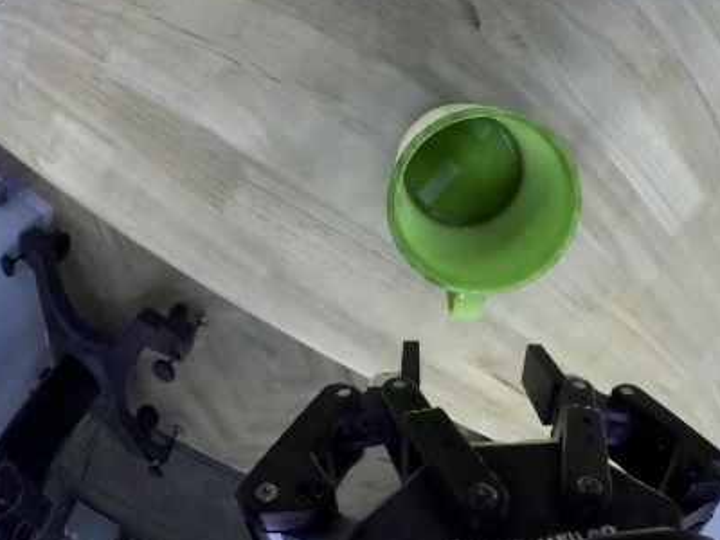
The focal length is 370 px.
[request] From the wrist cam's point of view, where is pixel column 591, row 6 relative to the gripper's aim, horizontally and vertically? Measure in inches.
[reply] right 3.4 inches, then up 8.4 inches
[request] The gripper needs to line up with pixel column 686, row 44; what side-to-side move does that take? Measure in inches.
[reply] right 6.6 inches
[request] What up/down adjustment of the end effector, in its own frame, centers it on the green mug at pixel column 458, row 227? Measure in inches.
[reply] up 2.0 inches
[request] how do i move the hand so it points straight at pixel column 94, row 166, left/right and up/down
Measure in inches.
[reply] left 11.6 inches, then up 4.9 inches
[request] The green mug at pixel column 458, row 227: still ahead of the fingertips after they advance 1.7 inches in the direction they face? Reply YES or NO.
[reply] YES
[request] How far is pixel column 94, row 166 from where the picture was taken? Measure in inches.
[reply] 8.1 inches
